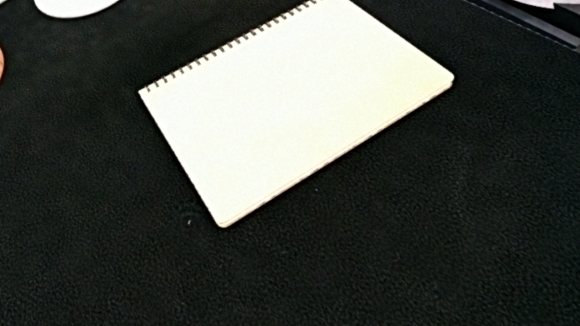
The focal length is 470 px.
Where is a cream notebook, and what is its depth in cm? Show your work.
Location: (302, 59)
Opposite edges: (179, 160), (394, 31)
Apparent size = sqrt((394 - 179)^2 + (160 - 31)^2) = 251 px
Real size ≈ 21.4 cm
Depth = focal length * real size / apparent size = 470 * 21.4 / 251 = 40.1 cm
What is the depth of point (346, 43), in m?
0.407
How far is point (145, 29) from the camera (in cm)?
48.1
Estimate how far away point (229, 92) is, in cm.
39.5
